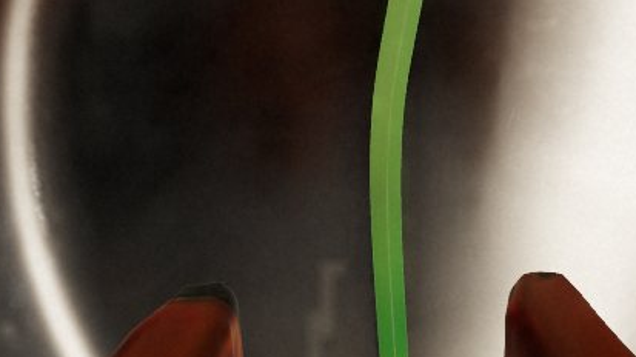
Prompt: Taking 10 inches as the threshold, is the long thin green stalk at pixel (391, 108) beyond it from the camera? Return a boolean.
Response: False

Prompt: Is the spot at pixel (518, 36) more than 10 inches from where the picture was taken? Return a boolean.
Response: False

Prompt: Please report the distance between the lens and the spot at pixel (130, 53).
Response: Approximately 5.7 inches.

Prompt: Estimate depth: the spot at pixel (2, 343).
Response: About 6.4 inches from the camera.

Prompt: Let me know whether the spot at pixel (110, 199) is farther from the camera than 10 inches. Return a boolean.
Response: False

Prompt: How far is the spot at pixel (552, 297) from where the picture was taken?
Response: Roughly 4.3 inches from the viewpoint.

